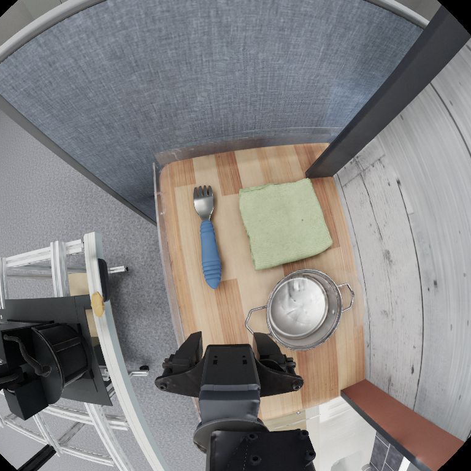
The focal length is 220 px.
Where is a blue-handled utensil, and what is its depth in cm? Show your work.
Location: (211, 251)
Edges: (203, 195), (213, 289)
Size in pixels = √((213 − 203)² + (289 − 195)²) = 95 px
Actual size ≈ 11.6 cm
Distance from the camera = focal length × actual size / size in pixels = 220 × 11.6 / 95 = 26.9 cm
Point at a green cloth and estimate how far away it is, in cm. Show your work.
Location: (298, 219)
Edges: (275, 183), (294, 261)
Size in pixels = √((294 − 275)² + (261 − 183)²) = 80 px
Actual size ≈ 10.4 cm
Distance from the camera = focal length × actual size / size in pixels = 220 × 10.4 / 80 = 28.6 cm
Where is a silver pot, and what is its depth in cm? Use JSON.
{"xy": [304, 321], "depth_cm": 25.4}
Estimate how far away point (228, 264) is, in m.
0.267
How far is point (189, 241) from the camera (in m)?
0.271
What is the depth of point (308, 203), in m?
0.272
